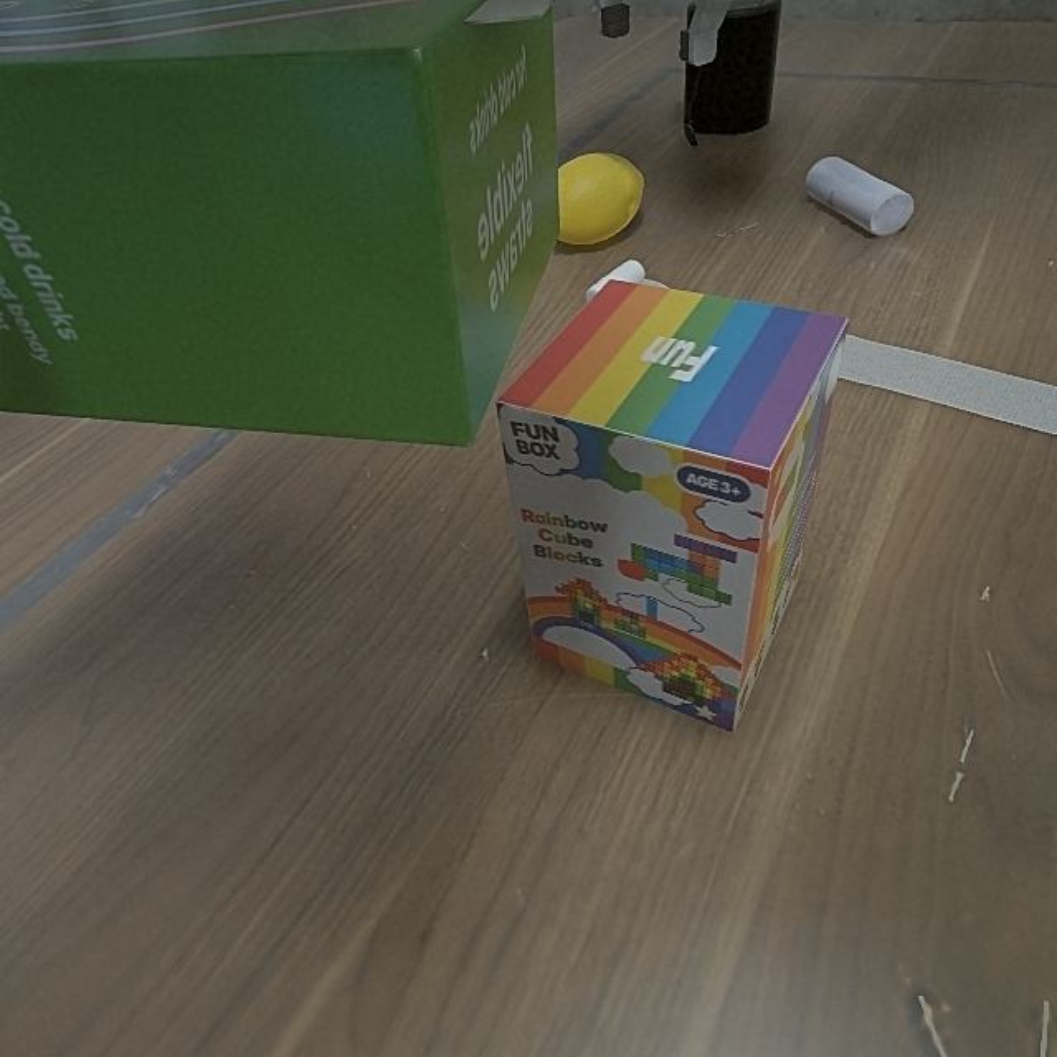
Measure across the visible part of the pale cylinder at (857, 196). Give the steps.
True size ≈ 3.4 cm
Edge pixels: (847, 217), (870, 173)
Apparent size = √((870 − 847)² + (217 − 173)²) = 50 px
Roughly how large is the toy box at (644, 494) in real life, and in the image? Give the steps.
True size ≈ 14.9 cm
Edge pixels: (607, 683), (686, 291)
Apparent size = √((686 − 607)² + (683 − 291)²) = 400 px
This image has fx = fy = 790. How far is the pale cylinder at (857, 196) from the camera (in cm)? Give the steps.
Depth = focal length × true size / apparent size = 790 × 3.4 / 50 = 53.7 cm
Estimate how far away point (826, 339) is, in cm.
24.7
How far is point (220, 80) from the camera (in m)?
0.09
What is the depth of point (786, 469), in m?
0.23
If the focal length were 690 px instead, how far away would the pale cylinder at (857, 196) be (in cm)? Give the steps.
Depth = focal length × true size / apparent size = 690 × 3.4 / 50 = 46.9 cm
